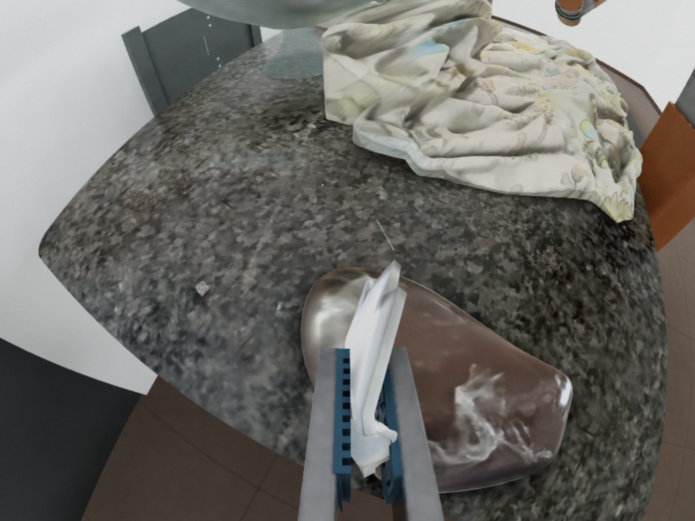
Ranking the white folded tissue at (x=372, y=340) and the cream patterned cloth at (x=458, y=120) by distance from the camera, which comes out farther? cream patterned cloth
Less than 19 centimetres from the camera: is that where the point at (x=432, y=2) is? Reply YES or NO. NO.
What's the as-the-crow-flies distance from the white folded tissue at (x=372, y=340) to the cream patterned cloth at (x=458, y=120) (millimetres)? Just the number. 351
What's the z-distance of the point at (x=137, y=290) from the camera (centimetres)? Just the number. 25.9
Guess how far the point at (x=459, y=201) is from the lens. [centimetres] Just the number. 31.3
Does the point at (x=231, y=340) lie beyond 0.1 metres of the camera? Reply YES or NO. YES.
